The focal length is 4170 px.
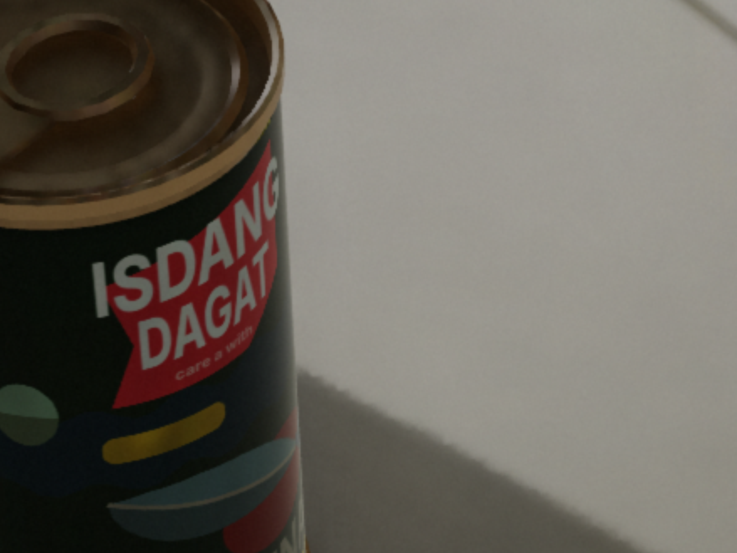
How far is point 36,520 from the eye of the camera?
502mm

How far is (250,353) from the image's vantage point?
19.63 inches

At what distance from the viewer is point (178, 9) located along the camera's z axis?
0.499 m

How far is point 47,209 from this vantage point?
46.8cm

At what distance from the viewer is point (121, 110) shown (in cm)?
48.7

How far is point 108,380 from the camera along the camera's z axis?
0.487m

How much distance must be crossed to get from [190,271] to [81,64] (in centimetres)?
3.0

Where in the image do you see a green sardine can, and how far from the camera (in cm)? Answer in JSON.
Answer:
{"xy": [141, 78], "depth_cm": 48.7}

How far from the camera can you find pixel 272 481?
1.693ft

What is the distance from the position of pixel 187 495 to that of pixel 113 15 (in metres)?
0.058

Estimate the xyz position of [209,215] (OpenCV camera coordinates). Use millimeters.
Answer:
(-18, -7, 479)

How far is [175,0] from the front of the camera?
19.71 inches

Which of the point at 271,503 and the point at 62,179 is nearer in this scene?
the point at 62,179

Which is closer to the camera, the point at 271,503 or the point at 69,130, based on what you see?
the point at 69,130

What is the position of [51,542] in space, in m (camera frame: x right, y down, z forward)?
(-0.038, 0.032, 0.504)

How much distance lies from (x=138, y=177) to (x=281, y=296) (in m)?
0.035

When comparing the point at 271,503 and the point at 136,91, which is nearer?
the point at 136,91

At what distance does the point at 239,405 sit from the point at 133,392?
0.67 inches
